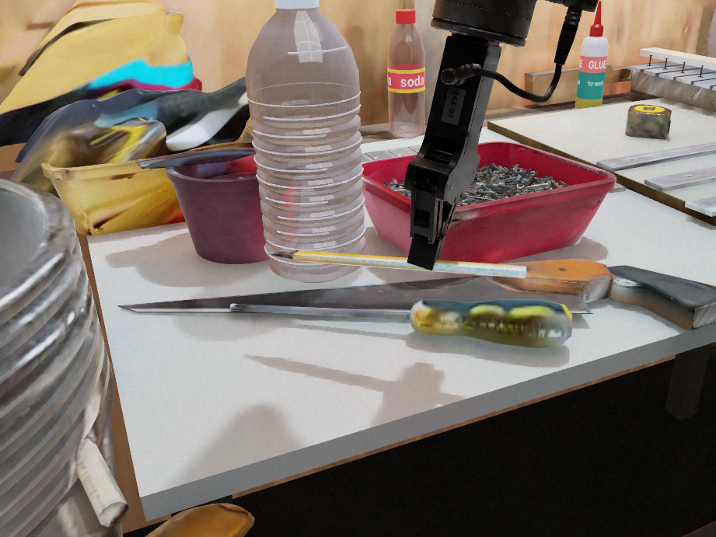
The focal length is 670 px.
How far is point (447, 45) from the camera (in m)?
0.377
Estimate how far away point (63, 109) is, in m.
0.706
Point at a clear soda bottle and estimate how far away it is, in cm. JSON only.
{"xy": [405, 102], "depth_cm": 96.8}
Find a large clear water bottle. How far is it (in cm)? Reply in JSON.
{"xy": [299, 150], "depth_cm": 51.6}
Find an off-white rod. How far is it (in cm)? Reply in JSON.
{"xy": [115, 504], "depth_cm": 35.8}
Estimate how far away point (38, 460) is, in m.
0.352
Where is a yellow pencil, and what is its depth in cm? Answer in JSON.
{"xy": [454, 268], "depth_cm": 43.0}
